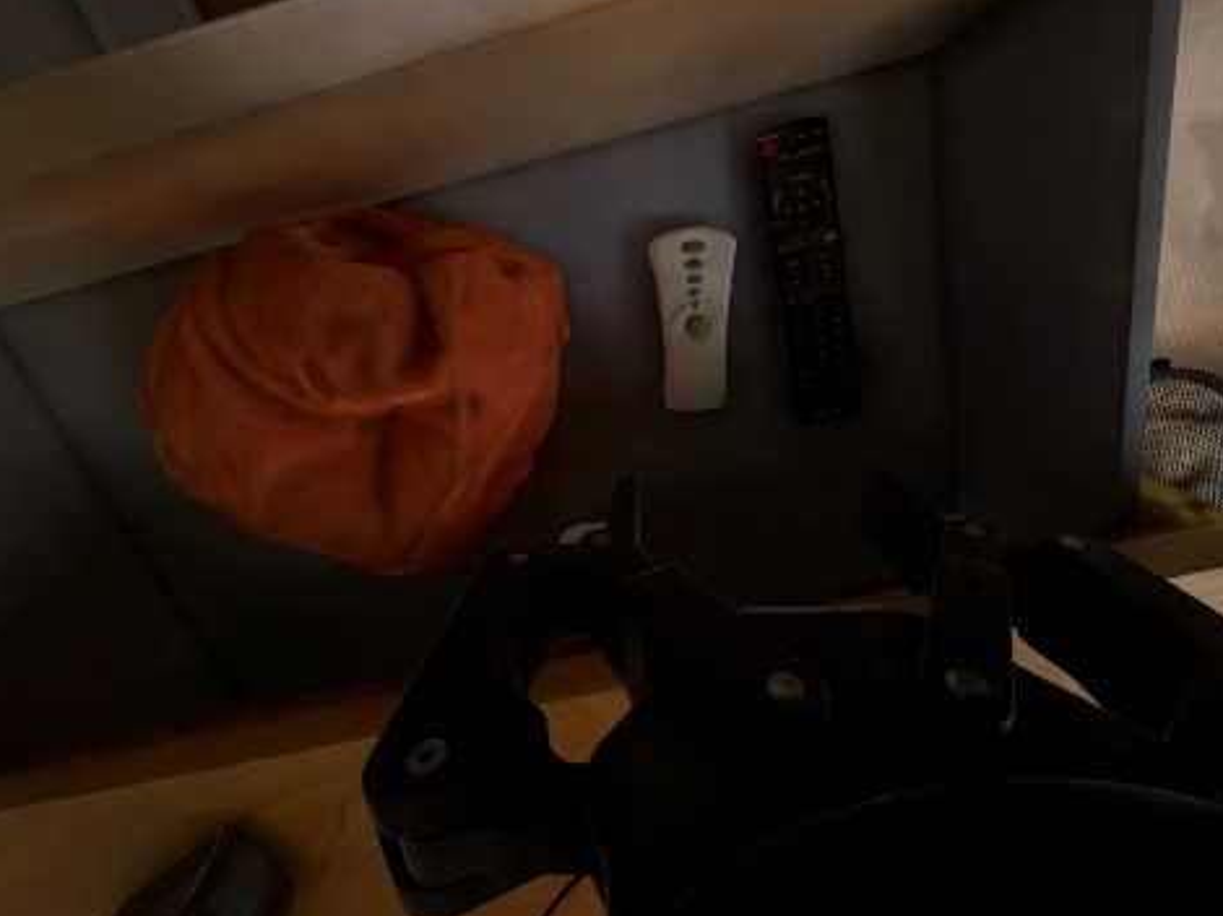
> Do you know how wide the black remote control at (800,178) is? Use a full sentence.
From the image, the width of the black remote control at (800,178) is estimated at 51 mm.
> Measure the black remote control at (800,178) for me, longest side. Use a full sentence.
The estimated length of the black remote control at (800,178) is 207 mm.
> To pick up the orange cloth, how wide is it across? Use a full sentence.
For the orange cloth, the width is 244 mm.
> Depth-wise, the black remote control at (800,178) or the orange cloth: which comes first? Use a full sentence.
Of the black remote control at (800,178) and the orange cloth, the one in front from the camera's view is the orange cloth.
